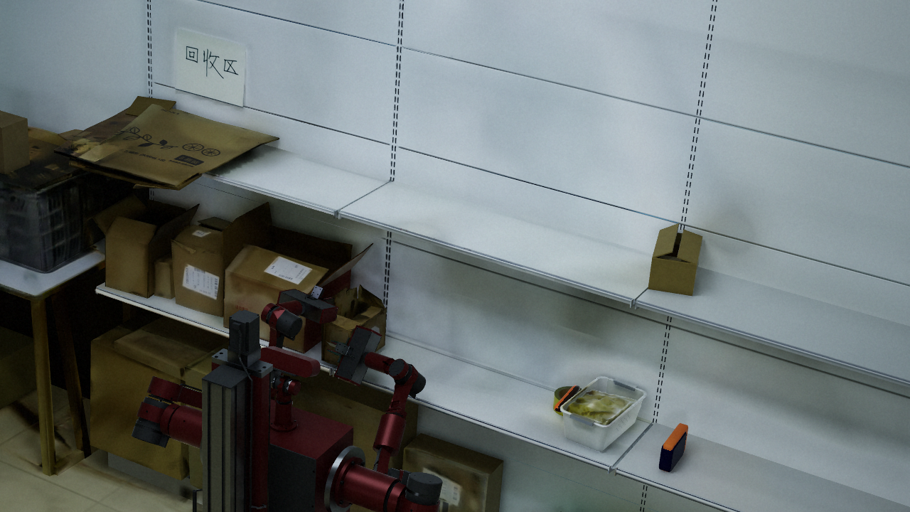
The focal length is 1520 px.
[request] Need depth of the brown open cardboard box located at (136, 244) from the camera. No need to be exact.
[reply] 4.7 metres
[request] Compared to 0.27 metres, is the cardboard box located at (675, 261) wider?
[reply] No
